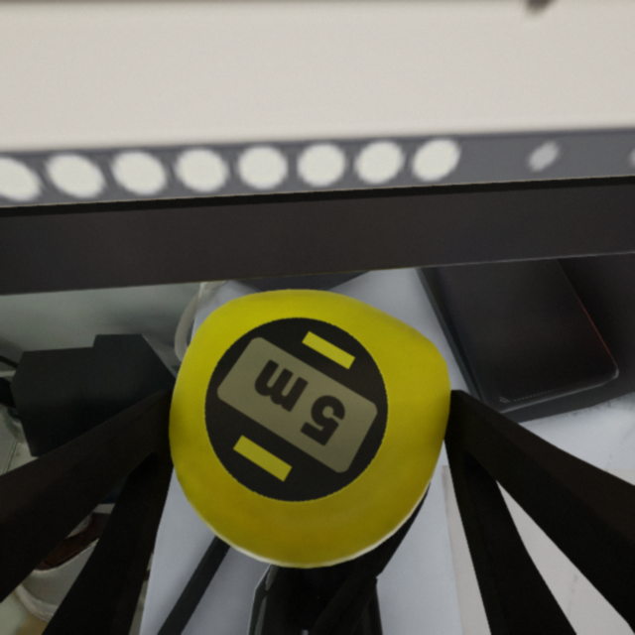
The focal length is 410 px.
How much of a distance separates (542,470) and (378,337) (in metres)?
0.04

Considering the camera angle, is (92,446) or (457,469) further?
(457,469)

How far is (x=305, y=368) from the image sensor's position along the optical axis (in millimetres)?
93

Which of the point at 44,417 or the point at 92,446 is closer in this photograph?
the point at 92,446

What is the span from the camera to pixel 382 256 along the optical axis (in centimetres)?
8.2

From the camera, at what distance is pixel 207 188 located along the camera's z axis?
66mm

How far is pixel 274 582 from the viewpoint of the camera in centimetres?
12.6

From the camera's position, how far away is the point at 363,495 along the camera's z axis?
8.3 cm

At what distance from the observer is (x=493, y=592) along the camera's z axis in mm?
78

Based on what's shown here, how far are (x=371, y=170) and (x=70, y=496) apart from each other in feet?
0.23

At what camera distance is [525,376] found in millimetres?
169

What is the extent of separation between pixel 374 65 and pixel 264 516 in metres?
0.08

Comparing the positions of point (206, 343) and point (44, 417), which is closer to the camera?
point (206, 343)

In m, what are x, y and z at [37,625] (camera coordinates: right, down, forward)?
(-0.503, 0.553, 0.729)

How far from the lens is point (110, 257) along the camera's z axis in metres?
0.07

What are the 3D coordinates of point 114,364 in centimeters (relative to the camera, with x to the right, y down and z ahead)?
(-25.3, 5.9, 50.7)

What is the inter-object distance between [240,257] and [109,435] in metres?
0.04
